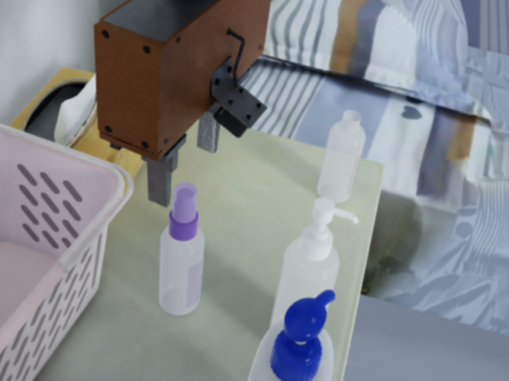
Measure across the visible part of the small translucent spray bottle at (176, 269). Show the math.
Actual size ~ 3.7 cm
Opposite edges: (159, 269), (202, 270)
Size in the image = sqrt((202 - 159)**2 + (270 - 269)**2) = 43 px
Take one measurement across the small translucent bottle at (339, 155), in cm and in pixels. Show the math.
Actual size ~ 3.9 cm
Opposite edges: (324, 152), (360, 160)
Size in the image = sqrt((360 - 324)**2 + (160 - 152)**2) = 37 px
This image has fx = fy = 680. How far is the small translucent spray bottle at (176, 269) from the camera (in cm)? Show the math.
Distance = focal length * actual size / size in the image = 680 * 3.7 / 43 = 58.5 cm
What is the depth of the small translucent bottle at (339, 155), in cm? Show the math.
Distance = focal length * actual size / size in the image = 680 * 3.9 / 37 = 71.7 cm
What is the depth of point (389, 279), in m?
1.008
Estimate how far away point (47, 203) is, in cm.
61.8
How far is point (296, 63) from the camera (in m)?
1.132
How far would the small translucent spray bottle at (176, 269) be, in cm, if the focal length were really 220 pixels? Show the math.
Distance = focal length * actual size / size in the image = 220 * 3.7 / 43 = 18.9 cm
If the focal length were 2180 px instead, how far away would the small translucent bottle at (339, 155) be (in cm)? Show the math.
Distance = focal length * actual size / size in the image = 2180 * 3.9 / 37 = 229.8 cm
